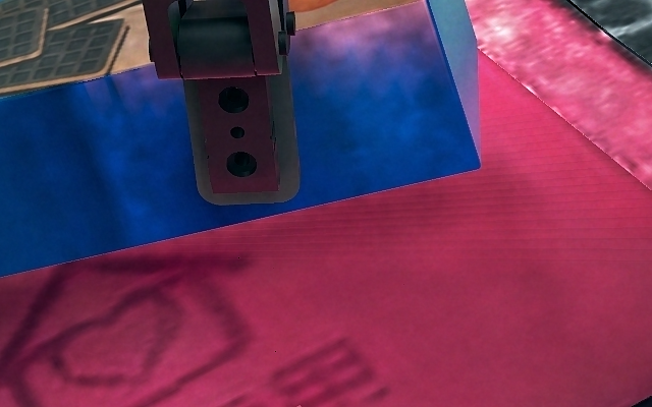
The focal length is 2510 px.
What's the depth to pixel [177, 92]? Answer in millimetres.
About 526 millimetres
what is distance of pixel [487, 217] to the camera
Answer in millimetres.
About 567 millimetres
What distance is there between pixel [629, 370] and pixel [51, 241]? Answer in millimetres.
About 131 millimetres
Work out how far pixel [177, 92] is from pixel [454, 352]. Answer in millimetres.
About 80 millimetres
What's the camera depth reading for pixel [454, 352]? Answer in millimetres.
About 530 millimetres
How far is pixel [625, 211] to pixel [487, 217]? Answer in millimetres.
About 33 millimetres
